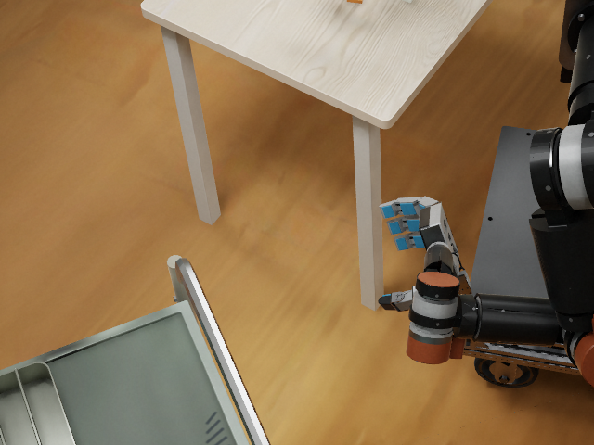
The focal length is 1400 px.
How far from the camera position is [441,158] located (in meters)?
3.509

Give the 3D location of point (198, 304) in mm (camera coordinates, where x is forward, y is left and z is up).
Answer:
(2142, 151, -126)

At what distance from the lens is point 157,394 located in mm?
2214

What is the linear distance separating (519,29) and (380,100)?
1.217 meters

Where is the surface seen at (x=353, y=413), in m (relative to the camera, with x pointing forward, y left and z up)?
(3.096, -0.124, -0.425)

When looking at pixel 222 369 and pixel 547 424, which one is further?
pixel 547 424

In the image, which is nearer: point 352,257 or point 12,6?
point 352,257

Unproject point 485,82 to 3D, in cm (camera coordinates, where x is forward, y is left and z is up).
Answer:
(364.9, -49.3, 36.7)

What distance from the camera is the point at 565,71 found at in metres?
2.298

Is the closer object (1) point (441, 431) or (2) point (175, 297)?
(2) point (175, 297)

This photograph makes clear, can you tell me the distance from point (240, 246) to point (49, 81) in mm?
775

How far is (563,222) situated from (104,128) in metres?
1.856

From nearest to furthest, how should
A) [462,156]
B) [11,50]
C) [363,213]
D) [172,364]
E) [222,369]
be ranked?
1. [222,369]
2. [172,364]
3. [363,213]
4. [462,156]
5. [11,50]

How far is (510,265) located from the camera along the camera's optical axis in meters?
2.848

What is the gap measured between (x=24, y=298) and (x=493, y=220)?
115.5 centimetres

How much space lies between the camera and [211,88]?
369.7cm

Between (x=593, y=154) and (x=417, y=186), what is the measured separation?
1.522 m

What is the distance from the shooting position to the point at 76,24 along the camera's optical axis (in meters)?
3.870

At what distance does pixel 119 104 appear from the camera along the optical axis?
12.089ft

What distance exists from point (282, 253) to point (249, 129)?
40.6 centimetres

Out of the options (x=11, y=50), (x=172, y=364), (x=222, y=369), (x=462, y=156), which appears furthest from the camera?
(x=11, y=50)

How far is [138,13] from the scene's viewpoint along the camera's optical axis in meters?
3.880

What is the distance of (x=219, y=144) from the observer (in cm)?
358.2
